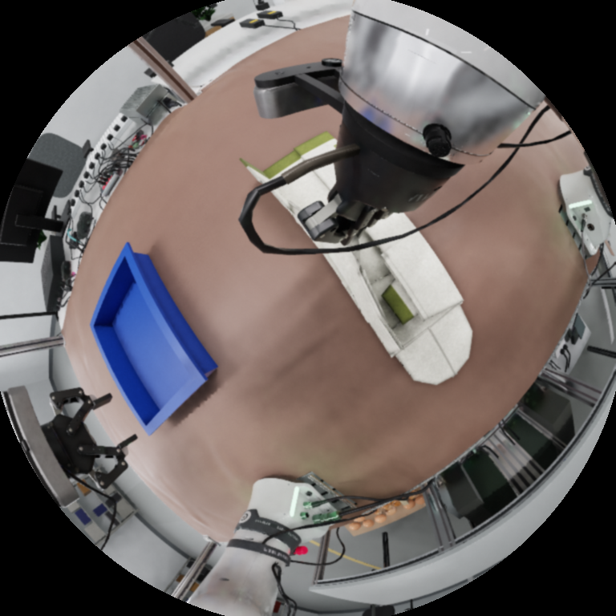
Query: Tell me the distance from the viewpoint to point (x=260, y=281). Use centimetres. Just the number.
Result: 37.0
Query: What is the distance between the camera and the hooded sweatshirt located at (x=435, y=335)? Use centimetres. Just the number.
Result: 31.7
Query: What's the as-the-crow-flies distance from the tub located at (x=139, y=296) to the hooded sweatshirt located at (x=435, y=335)? Use centimetres. Just the number.
Result: 63.3
Query: Which sits closer to the camera, the tub located at (x=139, y=296) or point (x=247, y=519), in this frame?
Result: point (x=247, y=519)
Query: Which one is closer up, point (x=401, y=374) or point (x=346, y=152)?
Result: point (x=346, y=152)
Query: depth from camera for point (x=496, y=220)
Use centimetres. Just the number.
Result: 28.6
Query: i need the depth for point (x=245, y=483)
Use centimetres. Just the number.
Result: 40.7
